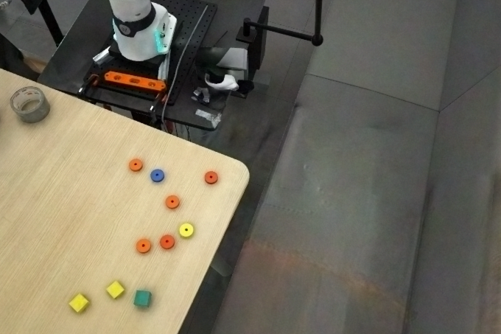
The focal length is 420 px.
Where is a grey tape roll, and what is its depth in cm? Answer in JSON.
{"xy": [21, 96], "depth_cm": 120.9}
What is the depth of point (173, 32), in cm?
134.7
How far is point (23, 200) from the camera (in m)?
1.103
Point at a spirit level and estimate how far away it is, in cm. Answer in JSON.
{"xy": [155, 85], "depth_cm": 128.9}
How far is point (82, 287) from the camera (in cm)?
100.8
